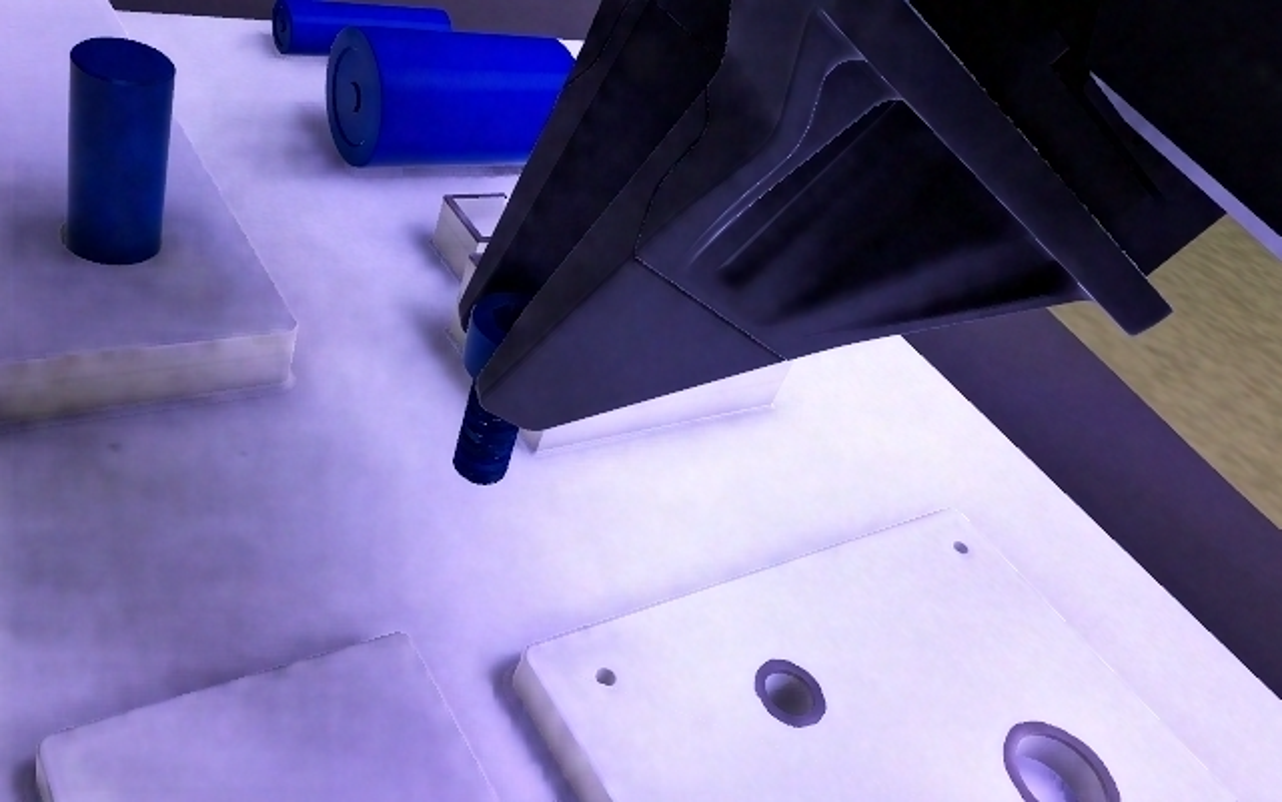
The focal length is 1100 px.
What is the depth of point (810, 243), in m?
0.125
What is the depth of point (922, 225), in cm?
12.4
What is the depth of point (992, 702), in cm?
19.5
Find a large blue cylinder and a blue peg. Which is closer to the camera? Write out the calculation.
Large blue cylinder: at (375, 89), depth ~ 25.7 cm
Blue peg: at (113, 95), depth ~ 17.8 cm
Depths: 17.8 < 25.7
Closer to the camera: blue peg
